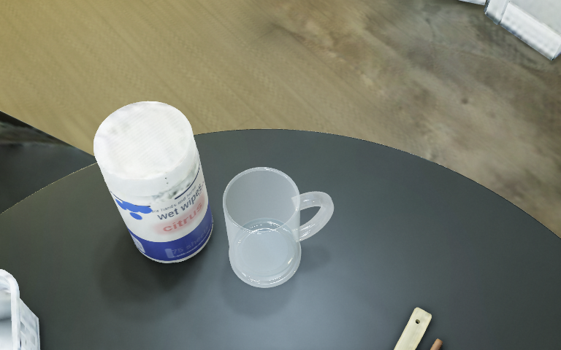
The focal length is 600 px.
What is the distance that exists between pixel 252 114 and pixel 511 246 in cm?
118.8

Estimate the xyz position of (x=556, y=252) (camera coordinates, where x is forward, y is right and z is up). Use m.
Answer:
(0.800, 0.367, -0.103)

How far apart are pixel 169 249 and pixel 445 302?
35.5cm

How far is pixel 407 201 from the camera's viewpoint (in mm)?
844

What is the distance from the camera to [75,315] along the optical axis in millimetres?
759

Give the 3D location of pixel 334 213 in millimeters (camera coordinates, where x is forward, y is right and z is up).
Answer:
(835, 74, -53)

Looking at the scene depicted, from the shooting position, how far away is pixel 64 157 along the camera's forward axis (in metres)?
1.244

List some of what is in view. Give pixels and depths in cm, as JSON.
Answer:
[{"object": "clear mug", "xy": [257, 205], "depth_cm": 77.7}, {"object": "white blue container", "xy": [155, 184], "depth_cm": 63.5}]

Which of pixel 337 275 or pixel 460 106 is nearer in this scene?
pixel 337 275

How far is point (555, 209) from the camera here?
169.7 cm

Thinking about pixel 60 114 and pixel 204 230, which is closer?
pixel 204 230

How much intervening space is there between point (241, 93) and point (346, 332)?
4.236 ft

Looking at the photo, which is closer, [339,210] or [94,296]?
[94,296]

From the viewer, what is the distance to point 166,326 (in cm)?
75.1

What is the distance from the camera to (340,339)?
0.740 m

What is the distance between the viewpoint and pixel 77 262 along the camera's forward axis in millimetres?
799

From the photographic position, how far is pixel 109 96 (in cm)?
193.3

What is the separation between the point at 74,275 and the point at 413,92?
1.395 meters
